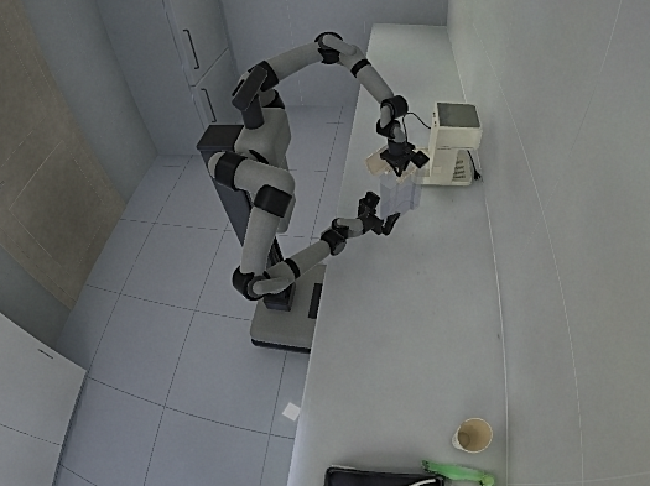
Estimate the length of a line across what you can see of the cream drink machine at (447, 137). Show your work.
Actual size ≈ 32.7 cm
Opposite edges: (437, 184), (456, 102)
Size in pixels = √((456 - 437)² + (184 - 102)²) = 84 px
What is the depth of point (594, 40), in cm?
53.1
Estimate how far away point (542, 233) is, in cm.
79.7
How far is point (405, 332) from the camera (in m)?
1.045
